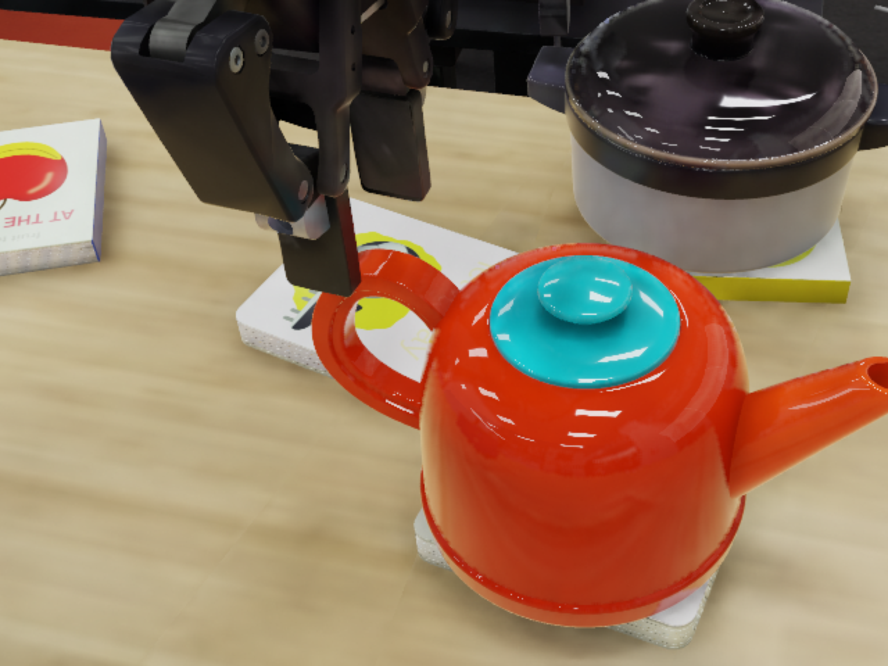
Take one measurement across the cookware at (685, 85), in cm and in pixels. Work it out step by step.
Physical size ≈ 12.6 cm
Edges: (565, 85), (878, 85)
Size in pixels = 878 - 565 = 313 px
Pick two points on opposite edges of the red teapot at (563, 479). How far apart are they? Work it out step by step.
Physical size ≈ 11.9 cm
Edges: (507, 610), (659, 258)
Size in pixels = √((659 - 507)² + (610 - 258)²) = 383 px
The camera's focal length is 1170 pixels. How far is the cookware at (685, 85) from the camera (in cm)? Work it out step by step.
Depth = focal length · physical size / size in pixels = 1170 · 12.6 / 313 = 47.1 cm
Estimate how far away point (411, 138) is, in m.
0.35
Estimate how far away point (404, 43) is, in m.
0.33
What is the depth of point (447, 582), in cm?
39.9
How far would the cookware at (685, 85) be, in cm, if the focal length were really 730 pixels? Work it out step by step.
Depth = focal length · physical size / size in pixels = 730 · 12.6 / 313 = 29.4 cm
